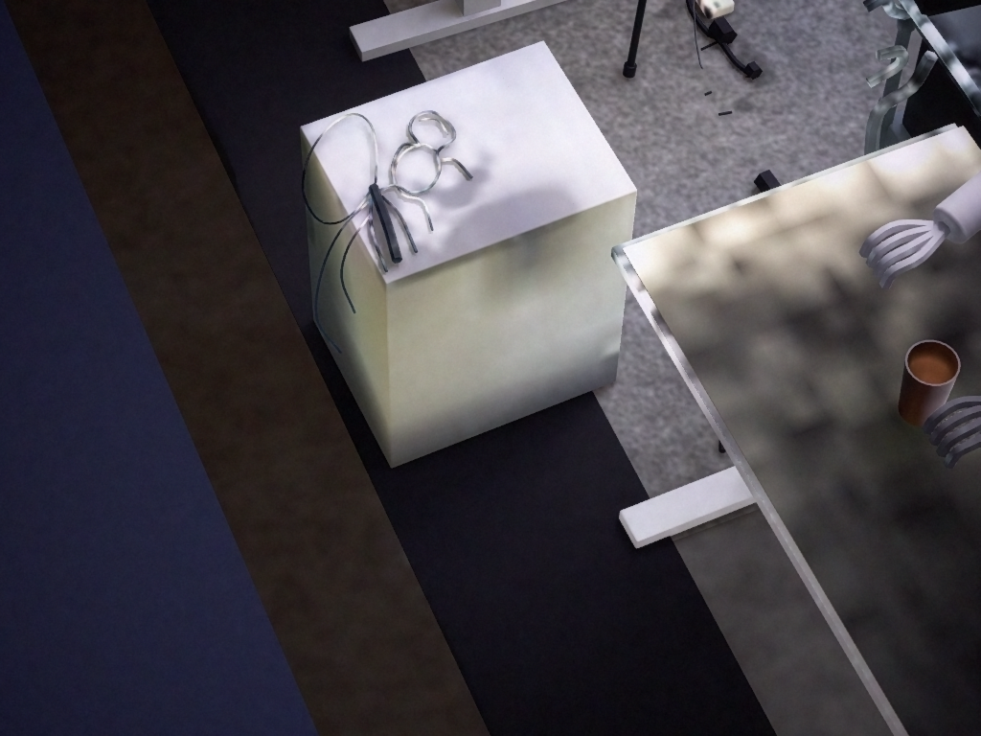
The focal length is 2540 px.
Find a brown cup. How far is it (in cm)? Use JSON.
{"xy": [933, 383], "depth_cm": 366.9}
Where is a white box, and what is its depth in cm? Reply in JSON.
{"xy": [451, 340], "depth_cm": 424.2}
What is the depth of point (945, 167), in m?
3.925
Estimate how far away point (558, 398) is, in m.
4.560
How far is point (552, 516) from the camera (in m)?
4.450
